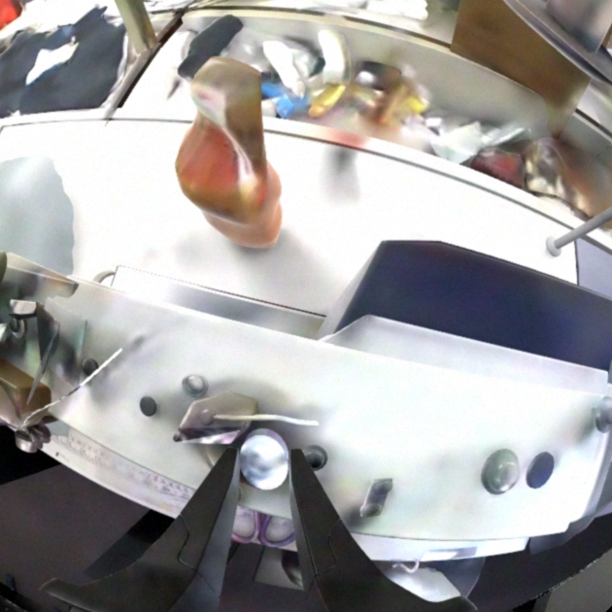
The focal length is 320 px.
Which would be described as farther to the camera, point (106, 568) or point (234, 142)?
point (106, 568)

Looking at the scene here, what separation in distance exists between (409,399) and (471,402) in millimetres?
33

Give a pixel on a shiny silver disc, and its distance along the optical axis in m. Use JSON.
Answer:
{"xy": [261, 459], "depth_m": 0.103}

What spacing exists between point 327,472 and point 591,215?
847 millimetres

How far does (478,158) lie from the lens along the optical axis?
535 millimetres

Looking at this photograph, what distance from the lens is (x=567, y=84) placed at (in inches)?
15.01

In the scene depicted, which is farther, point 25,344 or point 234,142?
point 234,142

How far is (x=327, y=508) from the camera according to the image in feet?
0.255

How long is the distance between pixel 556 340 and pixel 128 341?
23.4cm

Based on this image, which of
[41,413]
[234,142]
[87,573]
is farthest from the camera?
[87,573]

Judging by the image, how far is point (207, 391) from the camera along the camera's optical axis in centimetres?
12.5

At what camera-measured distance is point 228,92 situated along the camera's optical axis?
0.499 feet

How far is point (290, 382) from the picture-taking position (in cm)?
12.7

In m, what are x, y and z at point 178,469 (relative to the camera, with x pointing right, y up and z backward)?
(-0.055, -0.075, -0.121)

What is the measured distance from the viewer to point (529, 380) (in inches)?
5.42

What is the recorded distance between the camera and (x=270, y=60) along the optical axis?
51.4cm

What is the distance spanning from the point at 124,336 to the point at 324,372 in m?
0.090

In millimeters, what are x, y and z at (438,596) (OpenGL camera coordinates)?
(193, -403, -282)
